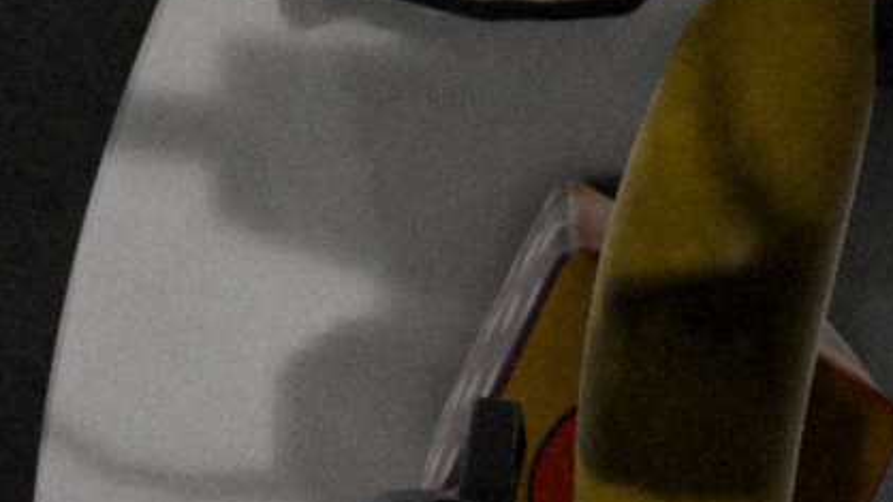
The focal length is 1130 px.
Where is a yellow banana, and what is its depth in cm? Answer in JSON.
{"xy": [733, 201], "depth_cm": 16.8}
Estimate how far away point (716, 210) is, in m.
0.17
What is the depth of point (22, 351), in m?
1.10
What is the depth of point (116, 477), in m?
0.31
